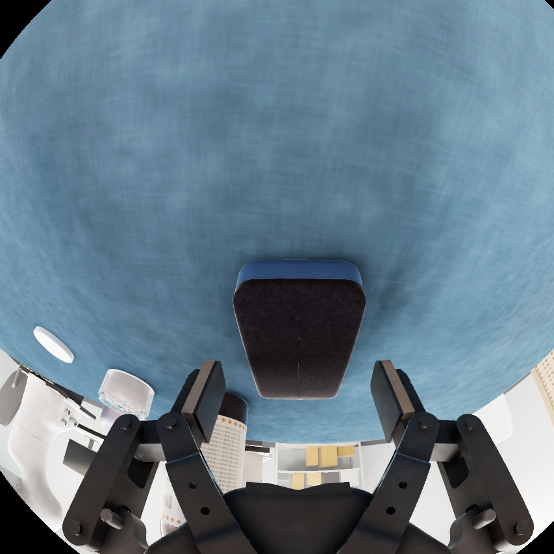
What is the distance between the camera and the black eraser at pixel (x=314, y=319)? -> 9.9 cm.
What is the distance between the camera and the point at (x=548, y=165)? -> 5.7 cm.
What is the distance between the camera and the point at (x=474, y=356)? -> 16.1 cm.
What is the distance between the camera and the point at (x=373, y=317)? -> 12.8 cm.
